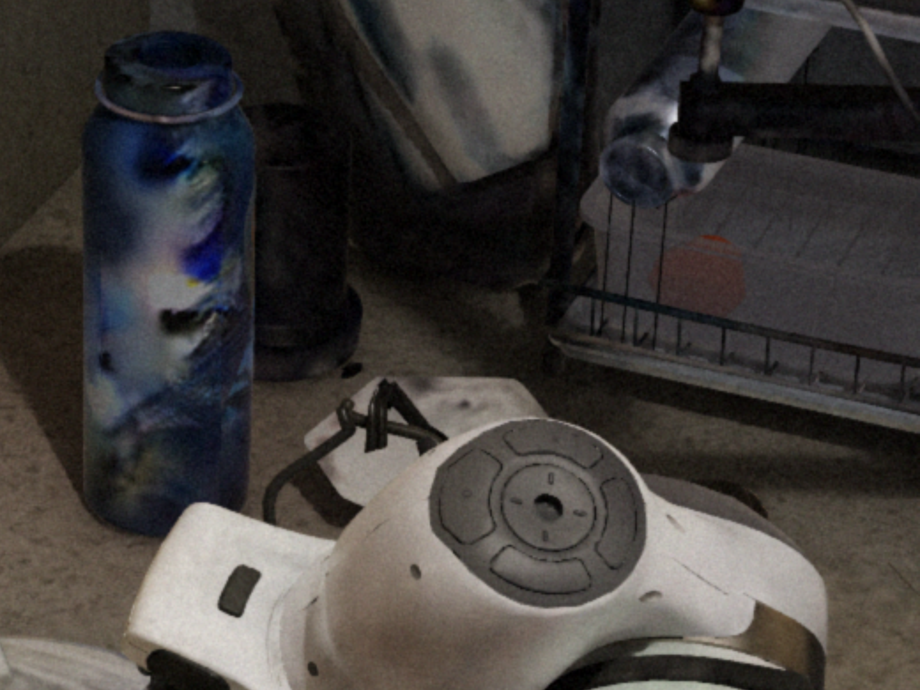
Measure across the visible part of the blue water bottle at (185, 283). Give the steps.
Real span: about 9.3 cm
Edge pixels: (83, 283), (254, 283)
Span in pixels = 254 - 83 = 171 px
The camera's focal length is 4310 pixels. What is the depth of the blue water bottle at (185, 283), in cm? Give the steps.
Distance from the camera = focal length * real span / span in pixels = 4310 * 9.3 / 171 = 234.4 cm
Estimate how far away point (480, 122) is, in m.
2.507
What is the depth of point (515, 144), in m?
2.510
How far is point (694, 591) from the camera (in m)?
1.438
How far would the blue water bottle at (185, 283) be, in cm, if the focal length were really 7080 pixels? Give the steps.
Distance from the camera = focal length * real span / span in pixels = 7080 * 9.3 / 171 = 385.1 cm
